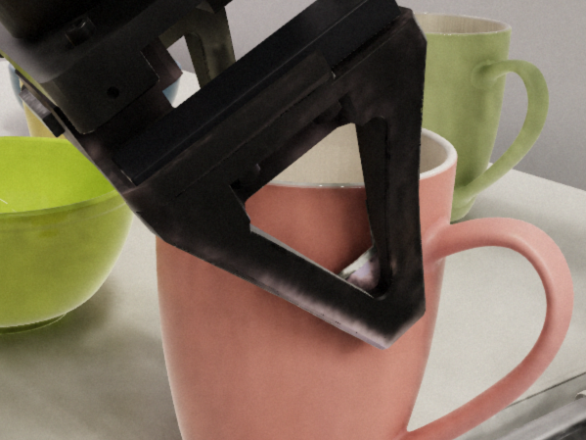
| the spot at [142, 415] z distance from camera | 33 cm |
| range the spot at [34, 278] to the spot at [392, 428] | 15 cm |
| the spot at [464, 315] camera distance | 42 cm |
